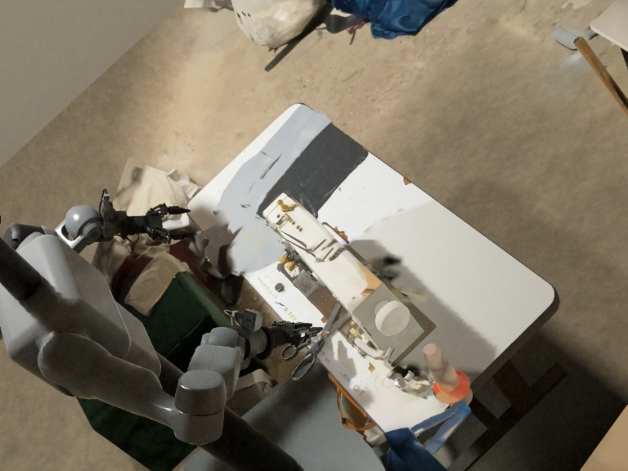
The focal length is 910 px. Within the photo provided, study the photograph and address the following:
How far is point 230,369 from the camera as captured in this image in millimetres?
1820

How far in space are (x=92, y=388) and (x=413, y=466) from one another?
708 millimetres

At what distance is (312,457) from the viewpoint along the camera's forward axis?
8.950 feet

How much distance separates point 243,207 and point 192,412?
113.7cm

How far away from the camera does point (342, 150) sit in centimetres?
264.1

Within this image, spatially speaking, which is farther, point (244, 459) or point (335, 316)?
point (244, 459)

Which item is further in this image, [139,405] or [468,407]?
[468,407]

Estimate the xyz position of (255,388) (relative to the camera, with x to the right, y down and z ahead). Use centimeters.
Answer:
(-20.3, 53.2, 316.3)

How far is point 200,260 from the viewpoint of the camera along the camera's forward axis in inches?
141.91

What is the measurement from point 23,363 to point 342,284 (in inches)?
27.61

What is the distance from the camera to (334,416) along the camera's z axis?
2.773m

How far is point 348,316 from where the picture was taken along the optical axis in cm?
228.3

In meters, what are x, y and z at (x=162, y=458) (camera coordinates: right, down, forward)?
(-0.540, 0.793, 3.243)

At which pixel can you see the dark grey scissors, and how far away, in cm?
(330,329), 228.7 cm

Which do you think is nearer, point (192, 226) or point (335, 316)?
point (335, 316)

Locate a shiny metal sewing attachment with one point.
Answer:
(401,383)

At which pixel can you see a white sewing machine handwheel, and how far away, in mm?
(390, 325), 1978 mm

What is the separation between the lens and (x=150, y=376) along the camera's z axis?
173.9 centimetres

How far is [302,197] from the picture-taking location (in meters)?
2.599

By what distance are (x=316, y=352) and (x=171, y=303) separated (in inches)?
39.99
